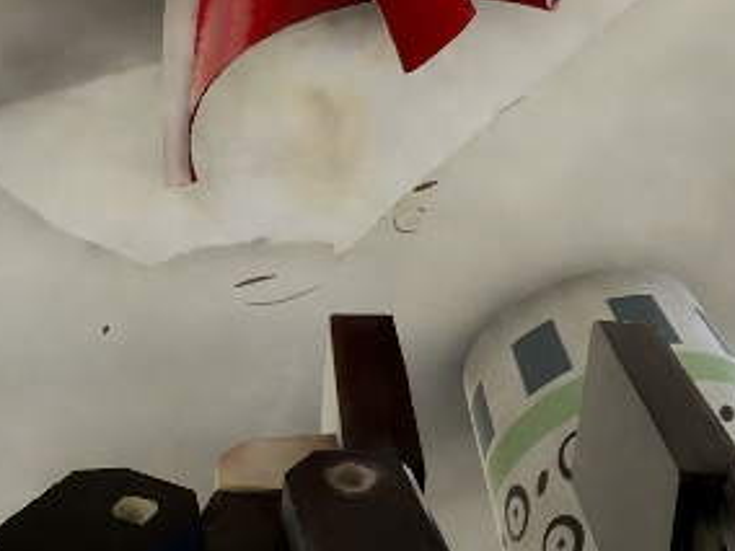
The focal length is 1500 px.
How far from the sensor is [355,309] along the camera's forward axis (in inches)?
13.37

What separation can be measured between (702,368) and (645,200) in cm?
3.9

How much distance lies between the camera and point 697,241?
1.156ft

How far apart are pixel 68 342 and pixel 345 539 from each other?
0.711 ft

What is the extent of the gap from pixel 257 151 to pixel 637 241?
0.10 m

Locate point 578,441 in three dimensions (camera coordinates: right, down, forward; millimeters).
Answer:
(24, 19, 176)

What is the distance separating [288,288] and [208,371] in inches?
1.19

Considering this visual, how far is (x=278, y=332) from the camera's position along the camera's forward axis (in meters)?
0.34

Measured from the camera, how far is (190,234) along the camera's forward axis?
11.98 inches

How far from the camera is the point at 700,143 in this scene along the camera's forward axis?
32.8 centimetres

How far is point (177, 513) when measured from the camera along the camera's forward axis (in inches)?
4.68

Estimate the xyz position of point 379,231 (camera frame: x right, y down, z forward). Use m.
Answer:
(0.002, -0.009, 0.323)

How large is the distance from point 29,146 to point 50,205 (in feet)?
0.05

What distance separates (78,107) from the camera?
277 millimetres

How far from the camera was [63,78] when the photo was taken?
0.889 feet

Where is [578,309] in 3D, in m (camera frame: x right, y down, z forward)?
(0.047, 0.008, 0.341)

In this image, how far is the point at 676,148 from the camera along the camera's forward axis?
328 millimetres
